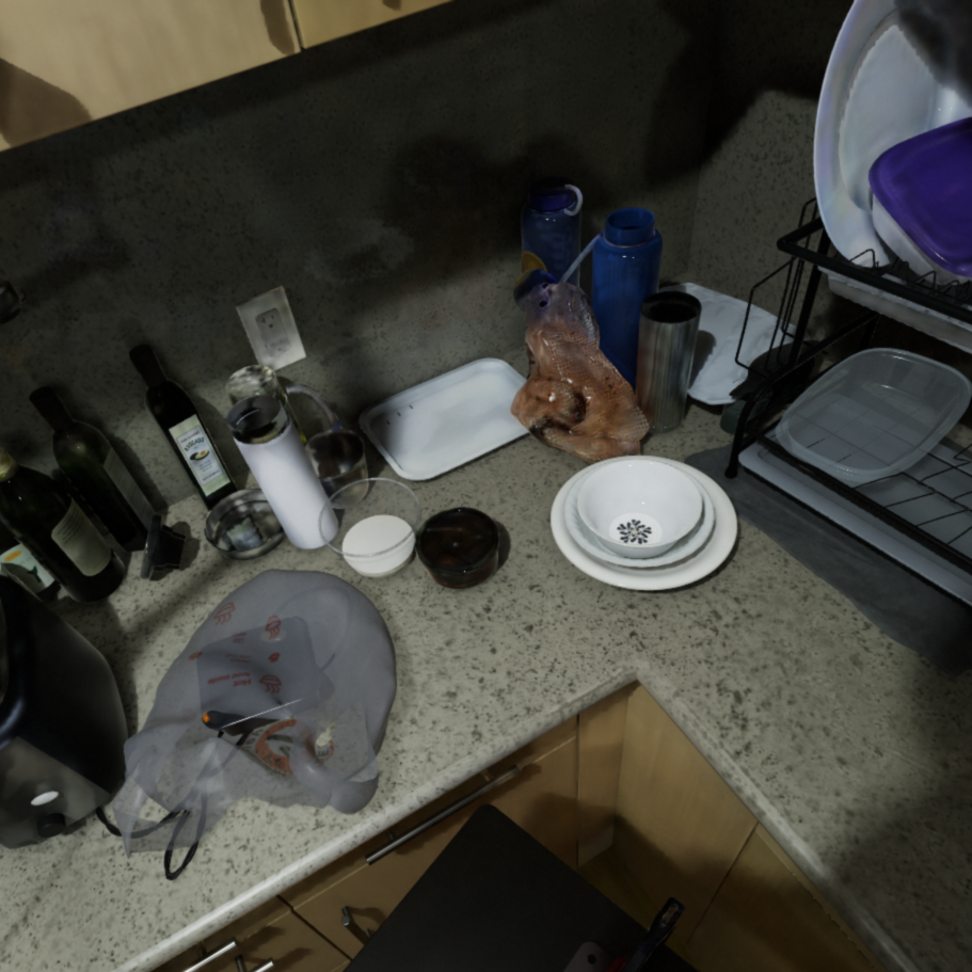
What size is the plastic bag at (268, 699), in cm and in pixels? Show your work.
Physical span ~ 27.1 cm
Edge pixels: (144, 724), (395, 675)
Span in pixels = sqrt((395 - 144)**2 + (724 - 675)**2) = 256 px
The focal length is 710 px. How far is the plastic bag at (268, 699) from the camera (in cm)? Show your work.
Depth = focal length * physical span / span in pixels = 710 * 27.1 / 256 = 75.2 cm
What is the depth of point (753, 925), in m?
0.909
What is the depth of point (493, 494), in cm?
101.2
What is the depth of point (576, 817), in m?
1.163
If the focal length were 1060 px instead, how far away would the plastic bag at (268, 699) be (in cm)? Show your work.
Depth = focal length * physical span / span in pixels = 1060 * 27.1 / 256 = 112.2 cm
